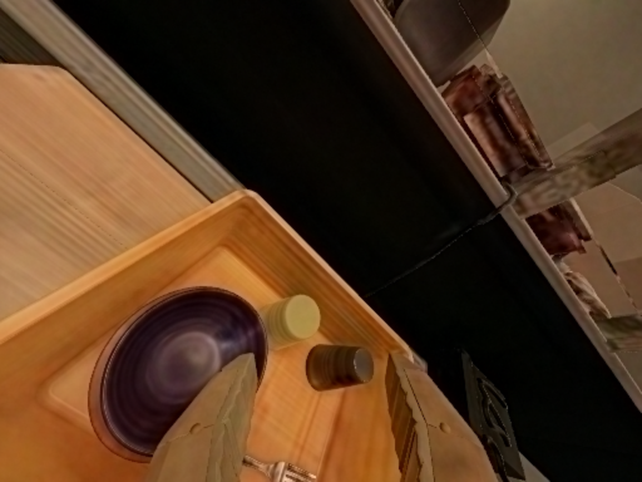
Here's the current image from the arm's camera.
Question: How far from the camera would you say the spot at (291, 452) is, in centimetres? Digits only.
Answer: 29.1

